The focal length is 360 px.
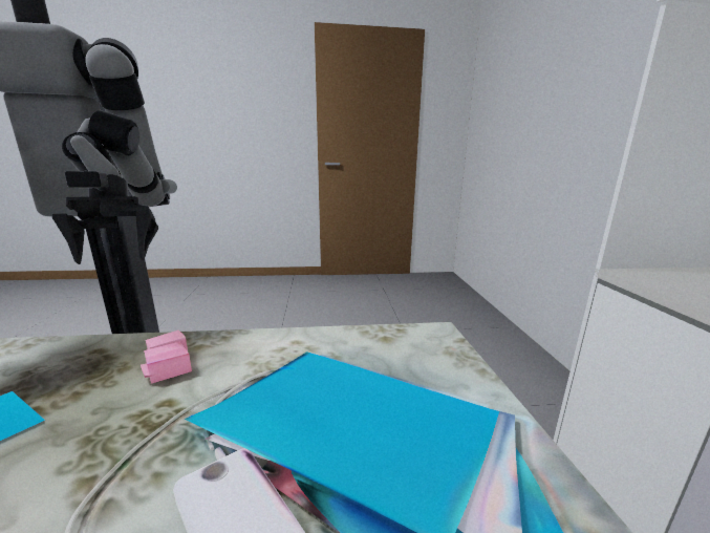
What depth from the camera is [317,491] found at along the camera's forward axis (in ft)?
1.044

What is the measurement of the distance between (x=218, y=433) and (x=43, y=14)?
103.7cm

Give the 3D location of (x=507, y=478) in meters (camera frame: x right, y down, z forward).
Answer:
(0.149, 0.211, 0.327)

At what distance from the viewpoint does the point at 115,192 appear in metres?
0.631

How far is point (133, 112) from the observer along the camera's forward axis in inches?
33.39

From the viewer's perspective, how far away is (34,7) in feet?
2.777

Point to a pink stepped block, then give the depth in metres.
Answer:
(168,363), 0.508 metres

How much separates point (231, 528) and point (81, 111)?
99.9 centimetres

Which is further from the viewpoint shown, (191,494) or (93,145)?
(93,145)

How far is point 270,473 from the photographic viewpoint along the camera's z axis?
0.345 meters

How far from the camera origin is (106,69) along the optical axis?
78.4cm

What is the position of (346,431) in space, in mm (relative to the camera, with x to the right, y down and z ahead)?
(-8, 186, 378)

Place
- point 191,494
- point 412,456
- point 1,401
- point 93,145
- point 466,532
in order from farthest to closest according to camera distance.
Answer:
point 93,145
point 1,401
point 412,456
point 191,494
point 466,532

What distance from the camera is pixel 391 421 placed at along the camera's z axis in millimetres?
400

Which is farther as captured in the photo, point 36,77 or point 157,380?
point 36,77

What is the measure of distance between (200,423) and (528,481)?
347 millimetres

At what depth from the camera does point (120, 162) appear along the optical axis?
0.723 metres

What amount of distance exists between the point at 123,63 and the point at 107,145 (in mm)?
252
